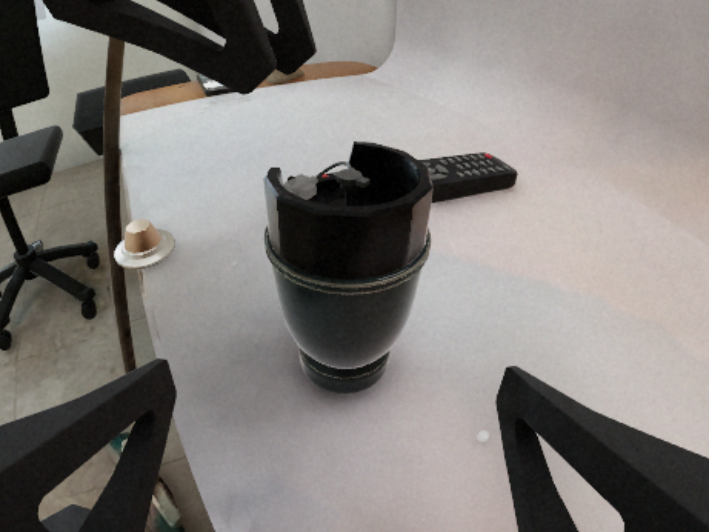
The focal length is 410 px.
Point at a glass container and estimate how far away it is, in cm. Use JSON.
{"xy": [332, 275], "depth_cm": 13.0}
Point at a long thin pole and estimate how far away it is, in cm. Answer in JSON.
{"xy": [113, 139], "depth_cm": 42.0}
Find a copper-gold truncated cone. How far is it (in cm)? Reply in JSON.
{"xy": [146, 242], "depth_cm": 25.7}
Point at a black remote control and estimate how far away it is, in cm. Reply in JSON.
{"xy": [451, 177], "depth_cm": 32.5}
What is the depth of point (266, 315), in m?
0.222
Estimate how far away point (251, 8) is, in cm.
10.0
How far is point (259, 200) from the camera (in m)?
0.328
